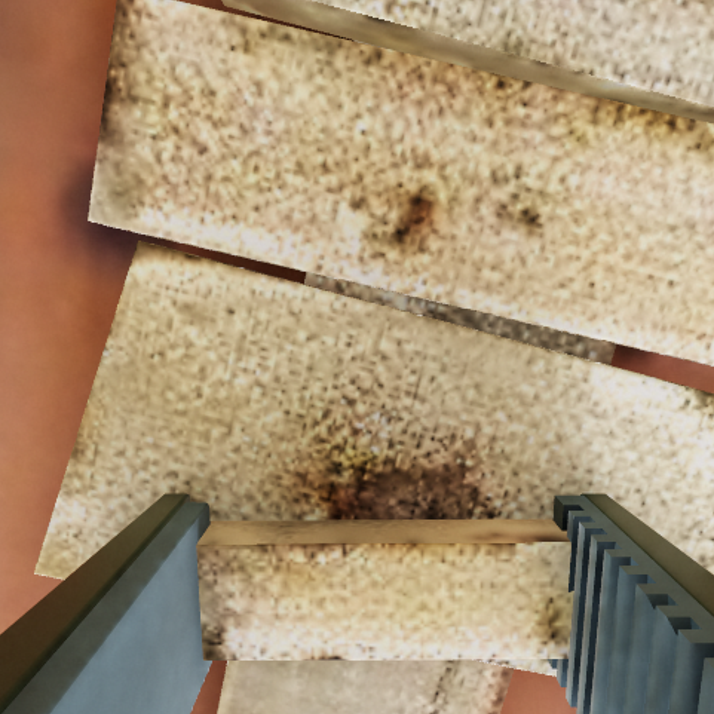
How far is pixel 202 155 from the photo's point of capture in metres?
0.080

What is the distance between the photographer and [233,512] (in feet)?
0.278

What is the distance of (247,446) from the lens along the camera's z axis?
0.275 ft

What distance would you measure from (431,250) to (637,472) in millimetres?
42

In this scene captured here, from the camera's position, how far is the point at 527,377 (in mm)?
82

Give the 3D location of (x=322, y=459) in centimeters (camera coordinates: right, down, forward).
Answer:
(-0.5, 1.5, 8.4)

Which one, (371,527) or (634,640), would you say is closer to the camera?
(634,640)

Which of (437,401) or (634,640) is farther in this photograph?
(437,401)

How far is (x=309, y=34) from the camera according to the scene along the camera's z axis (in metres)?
0.079

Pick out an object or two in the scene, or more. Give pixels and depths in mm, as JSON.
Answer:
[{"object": "small thin wooden block", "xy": [521, 581], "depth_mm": 74}, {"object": "narrow long wooden block", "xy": [220, 144], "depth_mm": 80}]

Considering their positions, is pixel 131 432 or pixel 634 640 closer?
pixel 634 640

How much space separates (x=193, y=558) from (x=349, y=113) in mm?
59

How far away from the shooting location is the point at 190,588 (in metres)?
0.072

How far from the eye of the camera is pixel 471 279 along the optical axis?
8.1 cm

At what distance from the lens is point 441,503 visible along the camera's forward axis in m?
0.084

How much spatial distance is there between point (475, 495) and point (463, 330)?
0.023m

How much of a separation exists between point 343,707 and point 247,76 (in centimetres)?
9.6

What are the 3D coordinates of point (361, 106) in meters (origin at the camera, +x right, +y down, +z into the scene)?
(0.001, -0.031, 0.079)
